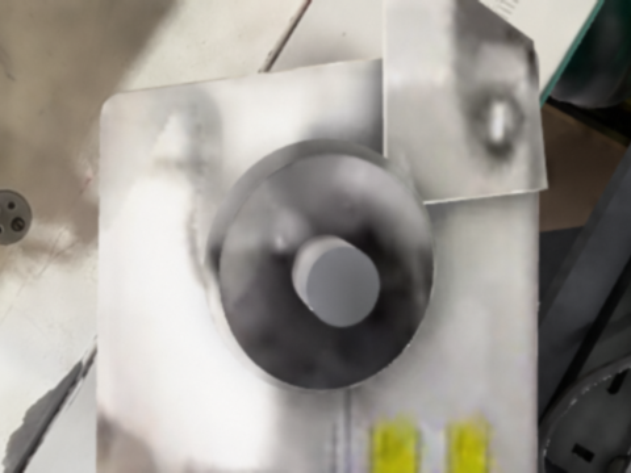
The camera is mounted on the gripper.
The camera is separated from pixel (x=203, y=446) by 75 millimeters.
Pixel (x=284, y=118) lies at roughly 75 millimeters from the camera.
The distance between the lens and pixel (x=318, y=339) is 57 millimeters.
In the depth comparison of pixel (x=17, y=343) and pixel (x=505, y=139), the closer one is pixel (x=505, y=139).
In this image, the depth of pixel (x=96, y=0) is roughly 250 millimeters.
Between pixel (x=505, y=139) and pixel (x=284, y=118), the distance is 30 millimeters.
